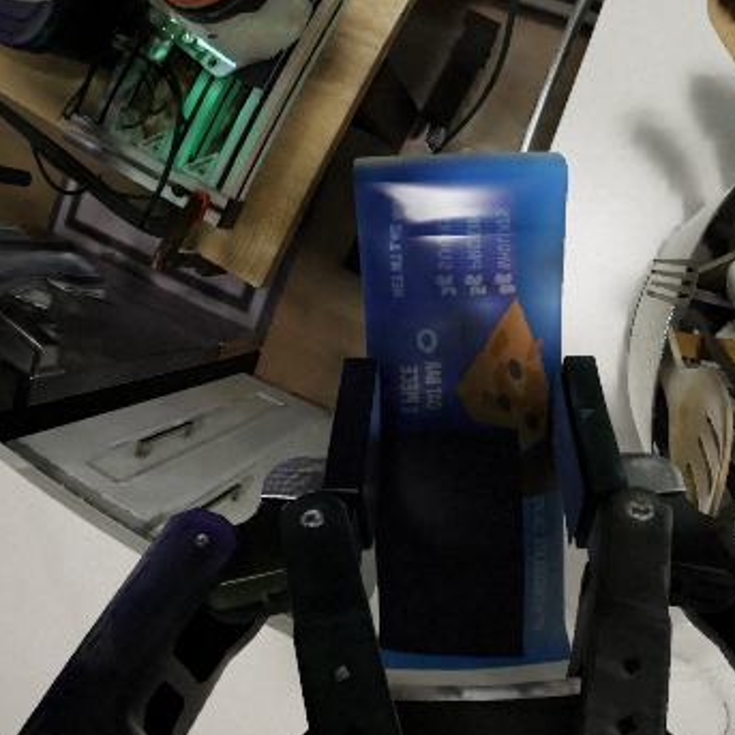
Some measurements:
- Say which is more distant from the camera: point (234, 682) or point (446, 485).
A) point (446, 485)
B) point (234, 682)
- B
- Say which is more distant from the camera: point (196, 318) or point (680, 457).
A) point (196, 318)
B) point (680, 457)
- A
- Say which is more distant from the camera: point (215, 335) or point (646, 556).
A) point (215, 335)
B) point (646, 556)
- A
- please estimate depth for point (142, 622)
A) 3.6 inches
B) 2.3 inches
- A
